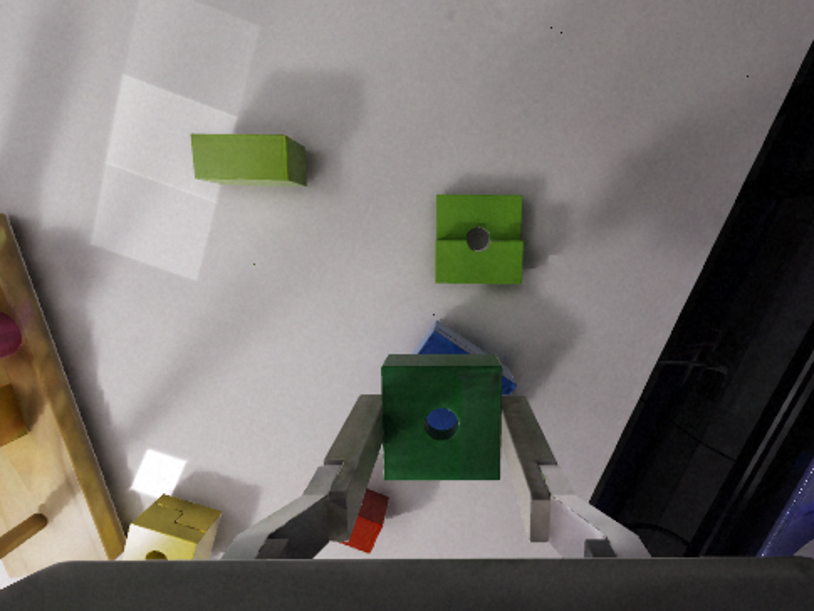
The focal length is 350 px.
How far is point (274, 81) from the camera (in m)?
0.236
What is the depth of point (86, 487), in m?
0.266
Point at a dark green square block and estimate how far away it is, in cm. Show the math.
Position in the image: (480, 442)
Edges: (441, 354), (441, 479)
Size in pixels = 479 − 354 = 125 px
Real size ≈ 6.2 cm
Distance = focal length × real size ÷ size in pixels = 350 × 6.2 ÷ 125 = 17.4 cm
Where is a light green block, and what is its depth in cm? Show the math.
Position in the image: (452, 262)
Edges: (479, 194), (479, 283)
Size in pixels = 283 − 194 = 89 px
Real size ≈ 6.1 cm
Distance = focal length × real size ÷ size in pixels = 350 × 6.1 ÷ 89 = 24.0 cm
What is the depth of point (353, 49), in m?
0.233
